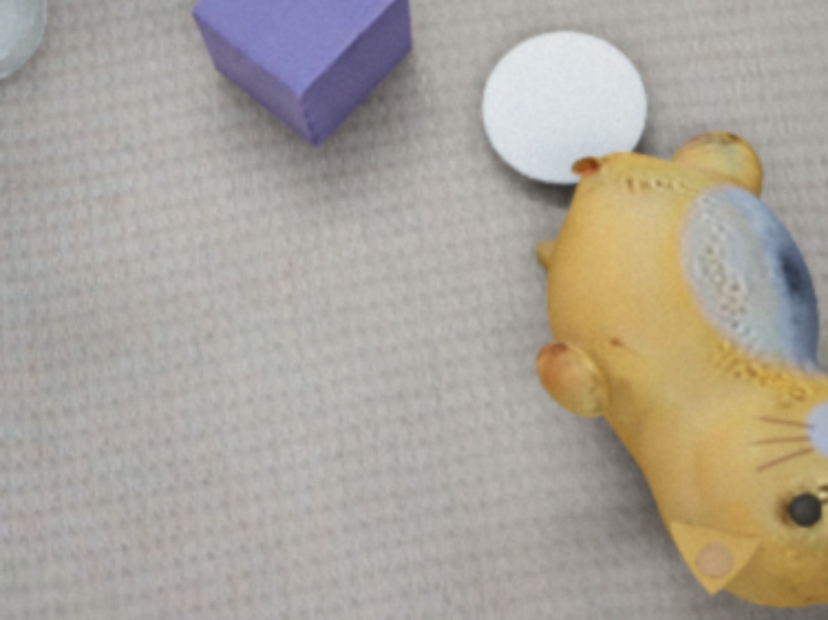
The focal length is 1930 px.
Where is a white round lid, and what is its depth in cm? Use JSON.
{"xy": [592, 98], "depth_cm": 90.9}
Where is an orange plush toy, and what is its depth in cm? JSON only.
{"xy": [780, 484], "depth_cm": 76.9}
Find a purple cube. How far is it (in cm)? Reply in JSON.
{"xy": [310, 60], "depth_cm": 86.5}
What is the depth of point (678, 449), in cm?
79.5
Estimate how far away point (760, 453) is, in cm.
77.3
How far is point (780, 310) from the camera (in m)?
0.794
